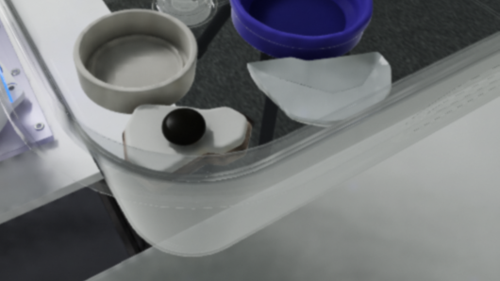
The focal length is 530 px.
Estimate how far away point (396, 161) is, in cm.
48.6
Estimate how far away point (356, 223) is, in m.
0.44
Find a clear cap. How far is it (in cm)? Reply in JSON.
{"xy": [194, 6], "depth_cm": 14.7}
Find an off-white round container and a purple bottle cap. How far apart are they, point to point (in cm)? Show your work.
Off-white round container: pixel (118, 66), depth ≈ 13.8 cm
Purple bottle cap: pixel (326, 20), depth ≈ 15.3 cm
Offset across the image ≈ 6.0 cm
Depth offset = 15.3 − 13.8 = 1.5 cm
Total distance = √(offset across the image² + depth offset²) = √(6.0² + 1.5²) = 6.2 cm
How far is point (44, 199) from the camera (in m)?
0.67
